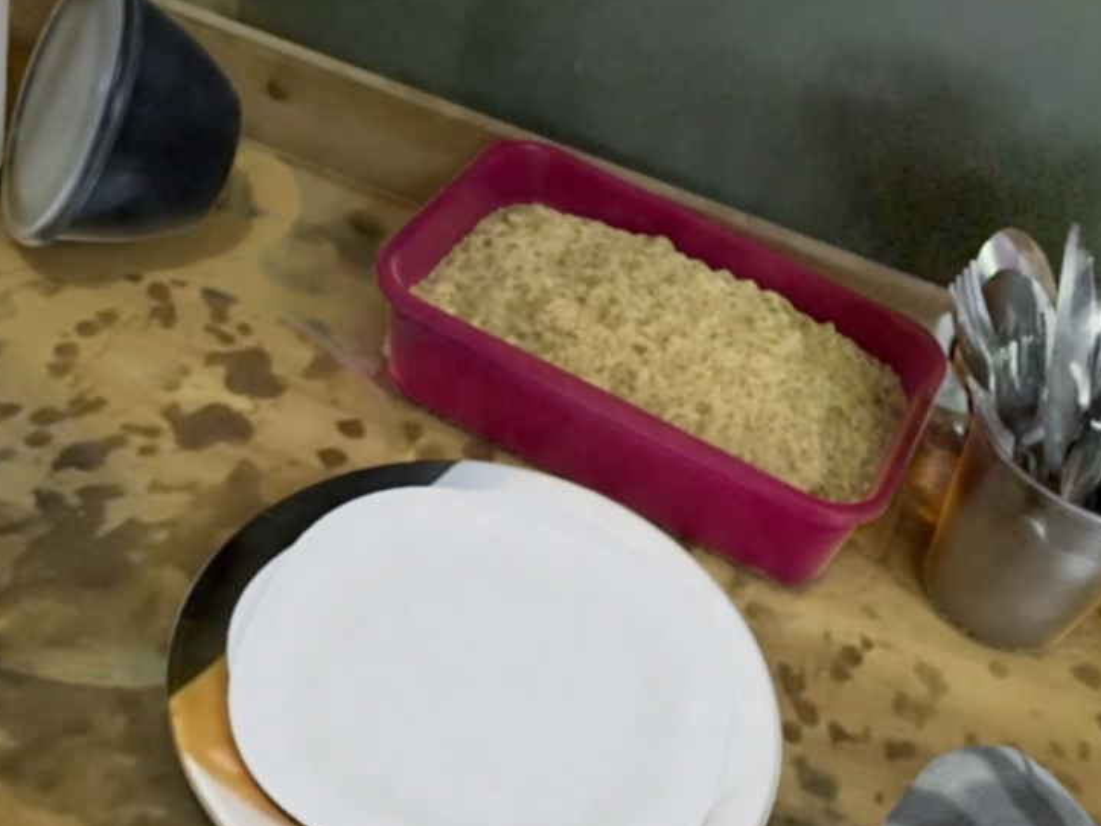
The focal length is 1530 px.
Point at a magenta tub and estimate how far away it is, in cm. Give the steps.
Pixel: (527, 392)
Edges: (400, 228), (899, 478)
Size in pixels = √((899 − 400)² + (478 − 228)²) = 558 px
True size ≈ 28.5 cm
Distance = focal length × true size / size in pixels = 1530 × 28.5 / 558 = 78.1 cm
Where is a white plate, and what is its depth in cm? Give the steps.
Pixel: (568, 659)
Edges: (251, 616), (720, 772)
Size in pixels = √((720 − 251)² + (772 − 616)²) = 494 px
True size ≈ 20.8 cm
Distance = focal length × true size / size in pixels = 1530 × 20.8 / 494 = 64.4 cm
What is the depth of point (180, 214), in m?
0.80
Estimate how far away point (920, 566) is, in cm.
82.6
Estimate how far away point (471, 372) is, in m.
0.77
